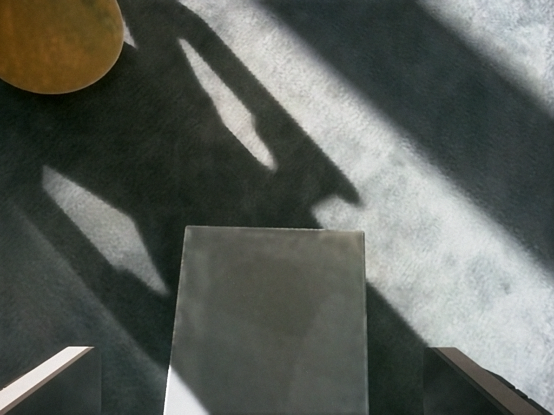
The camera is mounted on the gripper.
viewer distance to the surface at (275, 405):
0.12 m.
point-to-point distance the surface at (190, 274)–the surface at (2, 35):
0.15 m.
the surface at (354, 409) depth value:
0.12 m.
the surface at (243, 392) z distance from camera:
0.12 m.
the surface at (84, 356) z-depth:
0.09 m.
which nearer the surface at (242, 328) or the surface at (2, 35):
The surface at (242, 328).
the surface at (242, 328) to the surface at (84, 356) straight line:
0.05 m.
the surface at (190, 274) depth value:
0.13 m.
